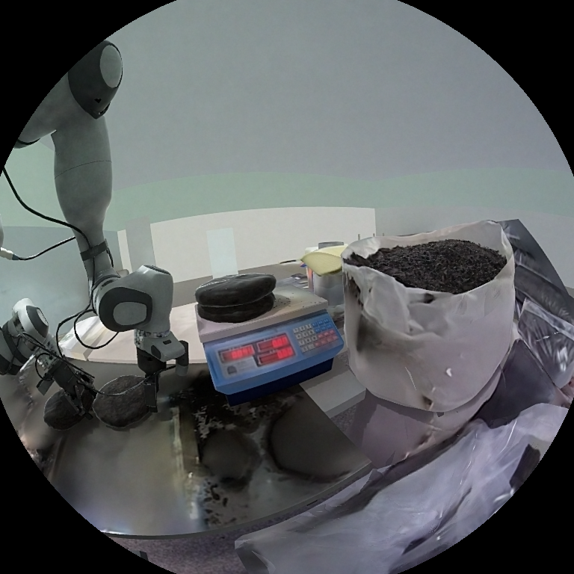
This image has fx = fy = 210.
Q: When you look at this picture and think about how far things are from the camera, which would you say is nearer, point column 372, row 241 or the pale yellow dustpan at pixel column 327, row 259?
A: point column 372, row 241
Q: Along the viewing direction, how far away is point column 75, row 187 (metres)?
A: 0.170 m
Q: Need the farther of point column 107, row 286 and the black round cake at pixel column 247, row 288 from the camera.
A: the black round cake at pixel column 247, row 288
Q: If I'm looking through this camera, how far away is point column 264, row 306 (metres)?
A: 0.499 m
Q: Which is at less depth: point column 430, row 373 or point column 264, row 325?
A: point column 430, row 373
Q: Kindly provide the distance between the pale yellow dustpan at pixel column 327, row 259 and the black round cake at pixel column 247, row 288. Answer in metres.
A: 0.494 m
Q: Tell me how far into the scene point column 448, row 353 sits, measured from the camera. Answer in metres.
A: 0.329 m
